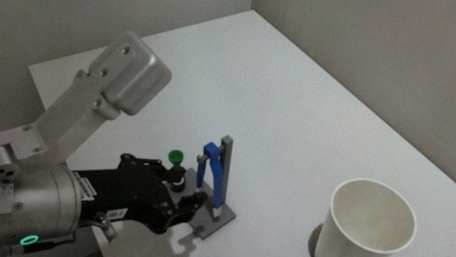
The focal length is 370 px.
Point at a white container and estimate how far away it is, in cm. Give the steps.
Position in the image: (371, 225)
Edges: (314, 254), (402, 196)
Span in pixels = √((402 − 314)² + (254 − 196)²) = 105 px
Real span ≈ 12.2 cm
Depth = focal length × real span / span in pixels = 370 × 12.2 / 105 = 43.0 cm
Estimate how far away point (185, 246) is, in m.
0.466
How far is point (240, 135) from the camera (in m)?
0.596
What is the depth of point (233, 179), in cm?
53.9
